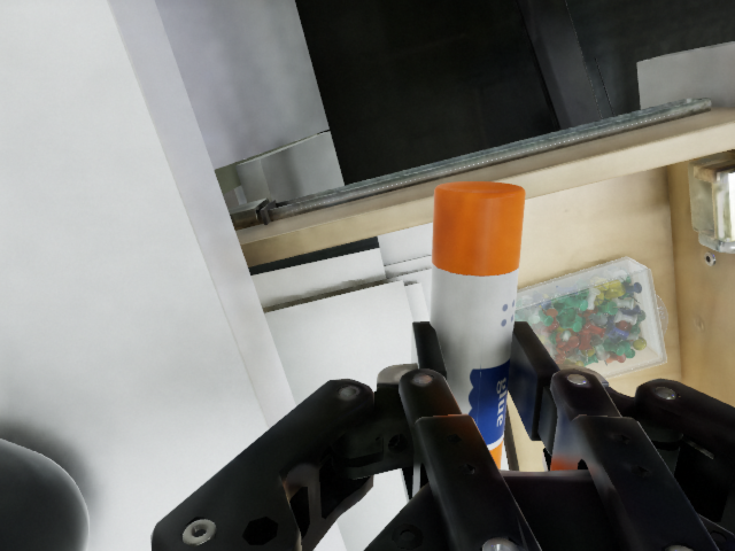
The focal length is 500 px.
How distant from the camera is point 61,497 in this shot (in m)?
0.173

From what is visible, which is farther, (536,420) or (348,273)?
(348,273)

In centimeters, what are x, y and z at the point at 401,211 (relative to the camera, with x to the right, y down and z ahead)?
(1.6, -3.0, 23.4)

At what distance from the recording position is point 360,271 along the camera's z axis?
315 mm

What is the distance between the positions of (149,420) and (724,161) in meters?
0.286

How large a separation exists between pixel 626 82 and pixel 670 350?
0.785m

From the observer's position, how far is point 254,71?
411 mm

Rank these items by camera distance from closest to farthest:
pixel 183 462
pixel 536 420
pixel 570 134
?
pixel 536 420, pixel 183 462, pixel 570 134

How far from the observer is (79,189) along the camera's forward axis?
16.0 centimetres

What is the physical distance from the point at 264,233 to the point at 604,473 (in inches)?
7.86

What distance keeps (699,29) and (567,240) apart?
0.877 m

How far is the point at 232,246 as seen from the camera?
195mm

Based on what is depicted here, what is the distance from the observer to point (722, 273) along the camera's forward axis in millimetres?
276

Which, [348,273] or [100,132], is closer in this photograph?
[100,132]

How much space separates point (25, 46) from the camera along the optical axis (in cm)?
14.7

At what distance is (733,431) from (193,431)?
0.168m

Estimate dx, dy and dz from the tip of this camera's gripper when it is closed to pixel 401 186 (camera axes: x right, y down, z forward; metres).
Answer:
(-0.016, -0.074, 0.105)

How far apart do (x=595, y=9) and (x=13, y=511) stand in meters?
1.075

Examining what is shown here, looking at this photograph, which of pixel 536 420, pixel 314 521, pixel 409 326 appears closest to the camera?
pixel 314 521

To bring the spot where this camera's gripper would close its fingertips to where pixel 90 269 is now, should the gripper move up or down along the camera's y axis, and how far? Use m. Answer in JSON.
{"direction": "up", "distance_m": 0.027}

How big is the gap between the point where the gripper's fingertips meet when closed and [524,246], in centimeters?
17.3

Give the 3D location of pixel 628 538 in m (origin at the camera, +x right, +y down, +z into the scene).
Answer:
(0.039, 0.039, 0.074)

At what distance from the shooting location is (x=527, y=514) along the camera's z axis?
85 mm

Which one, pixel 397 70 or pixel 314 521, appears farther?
pixel 397 70

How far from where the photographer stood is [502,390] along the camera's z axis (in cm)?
16.1

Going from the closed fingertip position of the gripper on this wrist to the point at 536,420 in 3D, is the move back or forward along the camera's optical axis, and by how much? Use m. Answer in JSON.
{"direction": "back", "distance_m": 0.034}

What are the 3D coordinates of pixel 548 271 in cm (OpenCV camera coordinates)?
(12.0, -0.3, 32.9)
